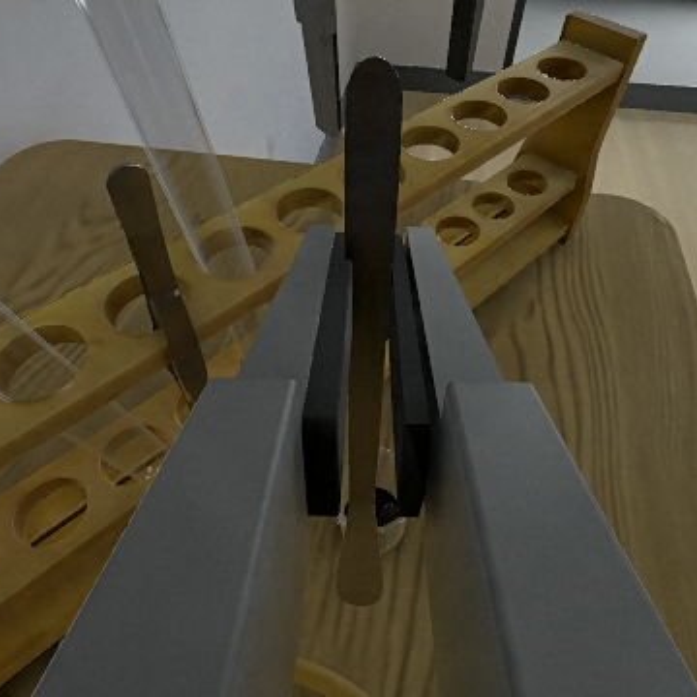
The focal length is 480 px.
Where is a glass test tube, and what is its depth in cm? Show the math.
Position in the image: (182, 132)
Edges: (143, 147), (202, 118)
Apparent span = sqrt((202 - 143)**2 + (147 - 118)**2) = 66 px
Actual span ~ 1.9 cm
Depth = focal length * actual span / apparent span = 480 * 1.9 / 66 = 13.8 cm
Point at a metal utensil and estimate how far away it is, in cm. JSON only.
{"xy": [132, 210], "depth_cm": 12.0}
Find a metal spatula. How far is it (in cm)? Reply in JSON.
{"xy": [370, 105], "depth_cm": 5.5}
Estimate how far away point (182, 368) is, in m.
0.16
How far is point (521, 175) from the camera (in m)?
0.34
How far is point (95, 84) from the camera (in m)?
0.58
